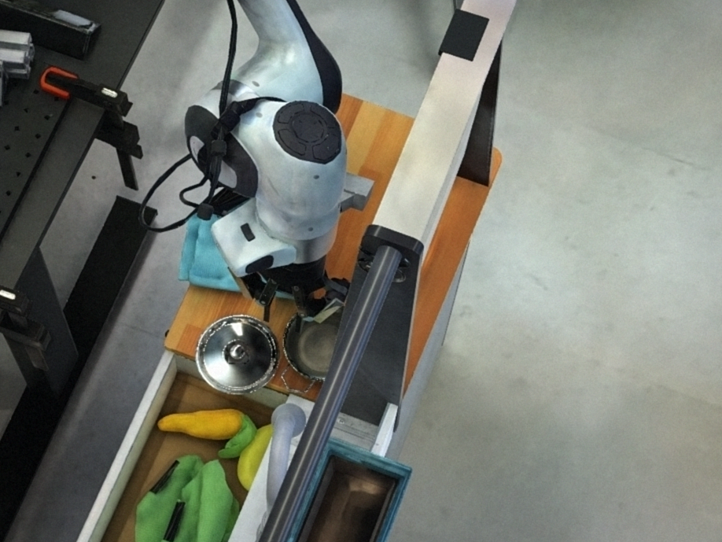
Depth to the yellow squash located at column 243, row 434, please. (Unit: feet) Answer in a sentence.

In this image, the depth of the yellow squash located at column 243, row 434 is roughly 6.2 ft.

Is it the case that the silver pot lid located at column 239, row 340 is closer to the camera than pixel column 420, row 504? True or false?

True.

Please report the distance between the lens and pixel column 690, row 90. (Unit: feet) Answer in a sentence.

The estimated depth of pixel column 690, row 90 from the camera is 8.9 ft.

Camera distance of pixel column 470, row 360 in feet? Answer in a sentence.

The camera sees pixel column 470, row 360 at a depth of 8.2 ft.

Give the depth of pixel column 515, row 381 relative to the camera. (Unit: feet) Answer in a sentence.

The scene depth at pixel column 515, row 381 is 8.2 ft.

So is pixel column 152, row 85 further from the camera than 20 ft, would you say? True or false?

False.

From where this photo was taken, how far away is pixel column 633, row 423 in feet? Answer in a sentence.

The estimated depth of pixel column 633, row 423 from the camera is 8.1 ft.

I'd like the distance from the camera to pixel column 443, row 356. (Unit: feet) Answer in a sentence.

The camera sees pixel column 443, row 356 at a depth of 8.2 ft.

